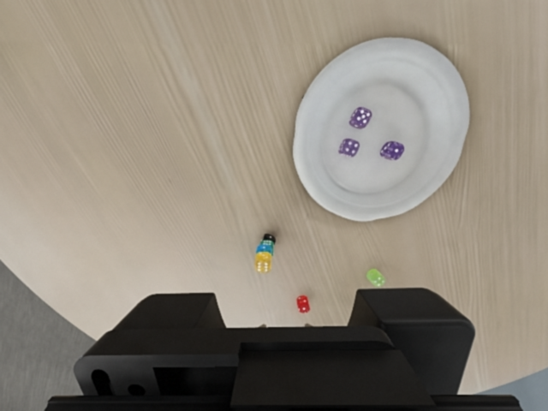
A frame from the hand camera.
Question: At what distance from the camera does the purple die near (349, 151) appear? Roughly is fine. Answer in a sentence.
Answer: Along the camera's viewing axis, the purple die near (349, 151) is 16 centimeters out.

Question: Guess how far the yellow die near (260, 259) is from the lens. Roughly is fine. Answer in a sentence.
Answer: From where the picture was taken, the yellow die near (260, 259) is about 15 centimeters away.

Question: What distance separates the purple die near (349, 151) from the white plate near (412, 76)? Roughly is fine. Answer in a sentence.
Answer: The distance separating the purple die near (349, 151) and the white plate near (412, 76) is roughly 8 centimeters.

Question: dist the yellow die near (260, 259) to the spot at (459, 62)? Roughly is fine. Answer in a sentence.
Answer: The estimated distance from the spot at (459, 62) to the yellow die near (260, 259) is 25 centimeters.

